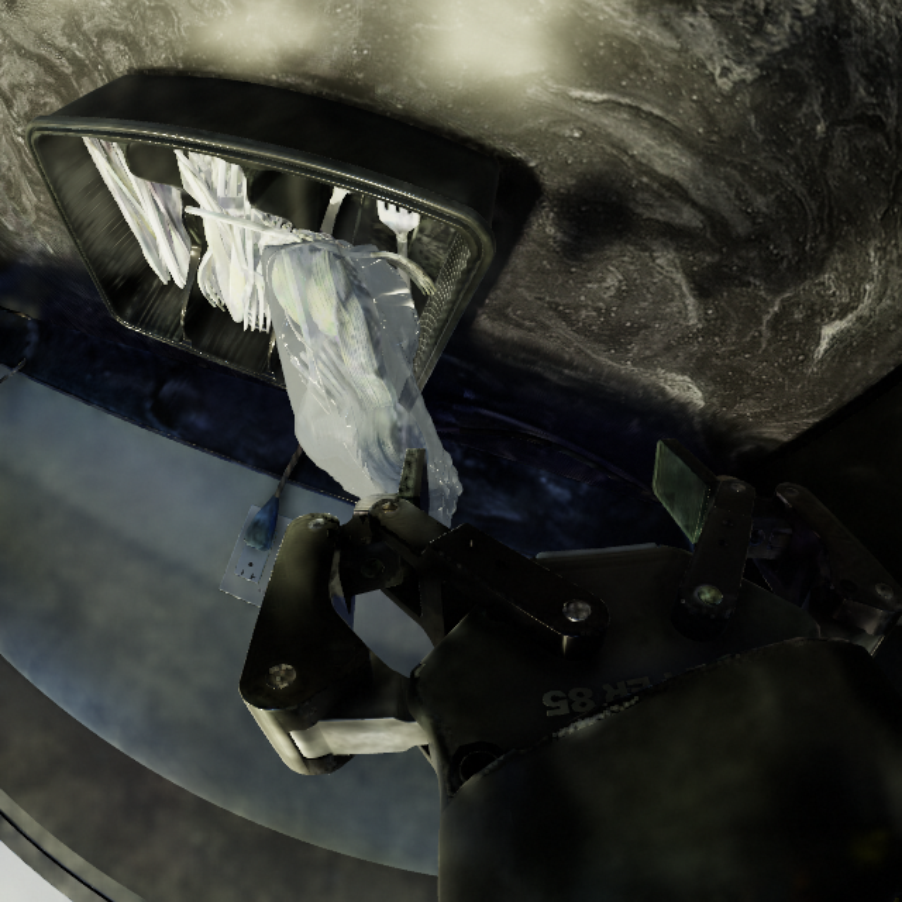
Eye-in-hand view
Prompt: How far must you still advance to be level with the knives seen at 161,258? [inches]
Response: 7.7

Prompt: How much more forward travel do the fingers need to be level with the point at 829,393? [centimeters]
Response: 10.0

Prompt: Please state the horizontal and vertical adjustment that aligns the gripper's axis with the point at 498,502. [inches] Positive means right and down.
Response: [0.9, 7.7]

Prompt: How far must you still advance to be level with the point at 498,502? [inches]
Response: 11.3

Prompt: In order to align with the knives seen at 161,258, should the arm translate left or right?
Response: left

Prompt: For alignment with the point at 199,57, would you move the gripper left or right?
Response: left

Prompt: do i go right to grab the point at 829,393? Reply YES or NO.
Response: YES

